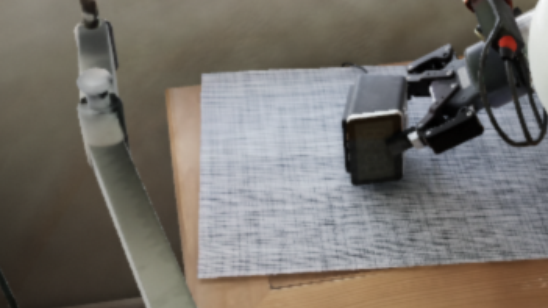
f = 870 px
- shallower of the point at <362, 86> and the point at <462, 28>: point at <362, 86>
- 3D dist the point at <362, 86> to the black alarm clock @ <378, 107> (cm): 4.2
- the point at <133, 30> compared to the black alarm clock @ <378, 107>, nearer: black alarm clock @ <378, 107>
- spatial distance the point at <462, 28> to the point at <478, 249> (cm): 42.4
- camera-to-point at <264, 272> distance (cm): 91.4
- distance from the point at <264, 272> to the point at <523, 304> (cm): 27.1
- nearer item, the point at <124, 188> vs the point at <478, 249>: point at <124, 188>
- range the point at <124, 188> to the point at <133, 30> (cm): 74.3
